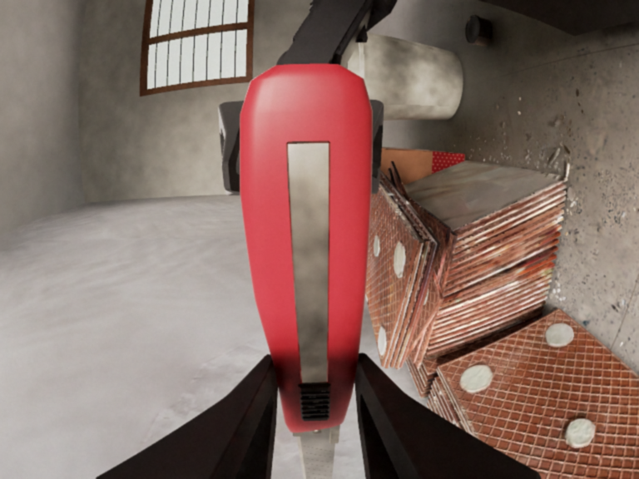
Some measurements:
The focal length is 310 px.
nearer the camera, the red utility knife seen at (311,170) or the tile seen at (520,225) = The red utility knife.
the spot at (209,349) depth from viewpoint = 617 mm.
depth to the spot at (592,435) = 200 mm.
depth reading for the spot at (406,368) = 555 mm.
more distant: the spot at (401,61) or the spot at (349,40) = The spot at (401,61).
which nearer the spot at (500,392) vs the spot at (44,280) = The spot at (500,392).
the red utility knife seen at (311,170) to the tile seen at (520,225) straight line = 478 mm.
